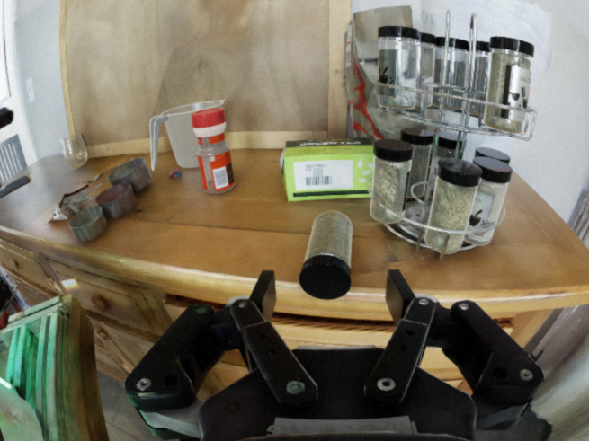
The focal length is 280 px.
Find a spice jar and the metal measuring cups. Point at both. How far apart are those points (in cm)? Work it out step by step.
Spice jar: pixel (388, 186), depth ~ 29.5 cm
Metal measuring cups: pixel (137, 171), depth ~ 40.7 cm
Difference across the image ~ 40.3 cm
Depth difference = 40.7 - 29.5 = 11.2 cm
Total distance = sqrt(difference across the image**2 + depth difference**2) = sqrt(40.3**2 + 11.2**2) = 41.8 cm
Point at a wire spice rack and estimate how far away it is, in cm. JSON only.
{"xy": [417, 214], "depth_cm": 35.2}
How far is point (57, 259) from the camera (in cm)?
40.0
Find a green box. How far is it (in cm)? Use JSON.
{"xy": [310, 162], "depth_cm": 36.7}
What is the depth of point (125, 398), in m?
0.794
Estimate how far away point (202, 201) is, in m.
0.397
